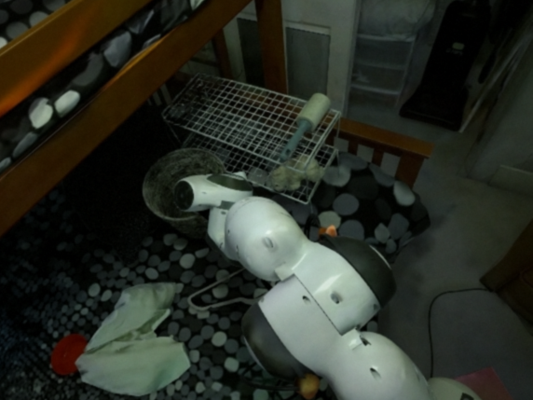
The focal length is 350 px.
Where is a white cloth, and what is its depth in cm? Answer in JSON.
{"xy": [138, 364], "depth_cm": 104.5}
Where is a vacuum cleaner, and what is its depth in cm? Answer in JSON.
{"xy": [457, 24], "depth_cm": 208.6}
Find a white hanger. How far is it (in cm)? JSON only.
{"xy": [215, 305], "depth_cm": 113.7}
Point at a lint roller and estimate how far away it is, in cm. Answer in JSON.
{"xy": [315, 103], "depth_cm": 102.7}
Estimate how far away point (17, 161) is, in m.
0.64
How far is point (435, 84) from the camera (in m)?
2.39
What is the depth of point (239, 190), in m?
0.78
